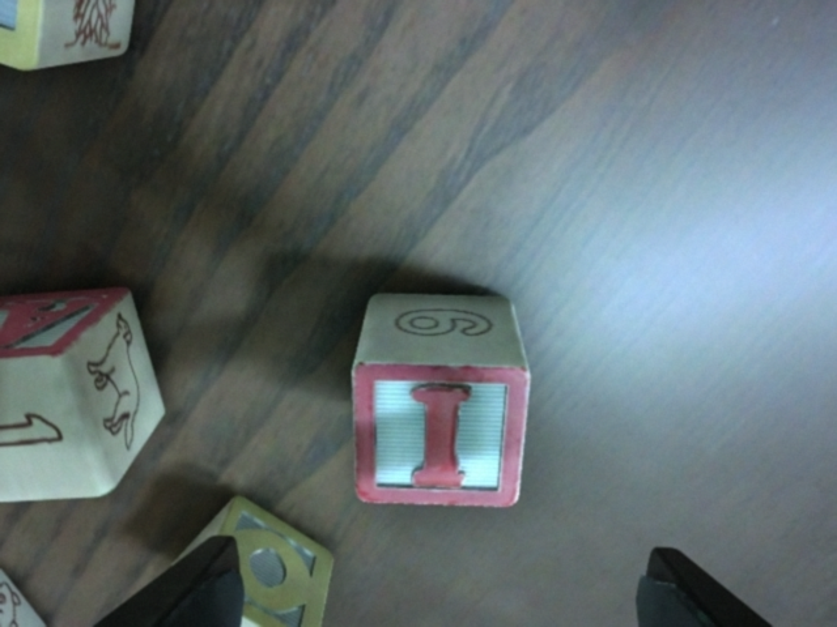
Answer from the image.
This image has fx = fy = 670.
> Measured only along the gripper's pointing direction, how far away from the fingertips is point (812, 609) (cm)? Roughly is fine. Leave out the unit.
6
> Looking at this frame, how far are the fingertips from point (168, 430) (cm)? Roughly is fine. Leave out the unit.
9
> can u tell if point (812, 609) is left or right of gripper
right
> If you want to line up with point (560, 465), is it a left or a right move?
right
> Estimate how far from the lens point (560, 465) is. Use cm. Roughly is fine. Leave out the unit.
16
> Robot, how far up or down in your own frame do you need to shift to line up with point (812, 609) (cm)? Roughly is fine. Leave out the unit. Use signs: + is up.
-7
